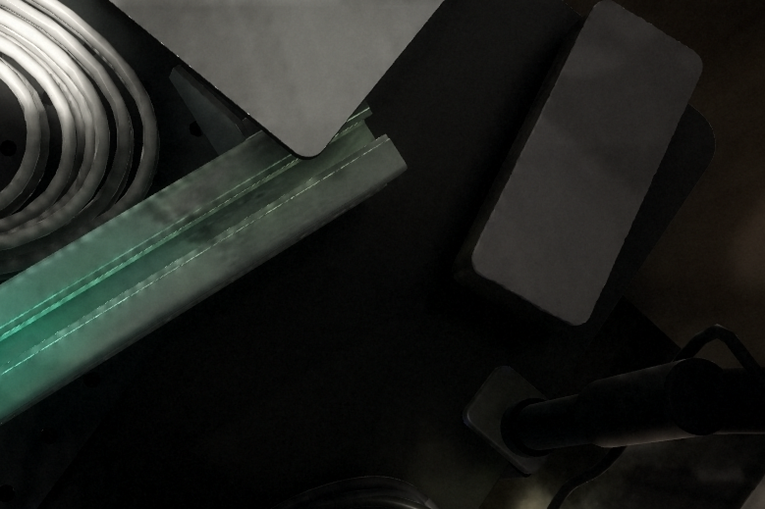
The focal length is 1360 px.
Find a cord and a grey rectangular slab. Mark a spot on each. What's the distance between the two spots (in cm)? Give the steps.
Cord: pixel (334, 489), depth: about 51.2 cm
Grey rectangular slab: pixel (638, 97), depth: about 54.5 cm
Gap across the image: about 19.6 cm
Depth gap = 54.5 - 51.2 = 3.3 cm
Total distance = sqrt(gap across the image^2 + depth gap^2) = sqrt(19.6^2 + 3.3^2) = 19.9 cm
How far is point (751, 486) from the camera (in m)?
1.363
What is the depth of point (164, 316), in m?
0.469
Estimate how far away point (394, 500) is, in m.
0.517
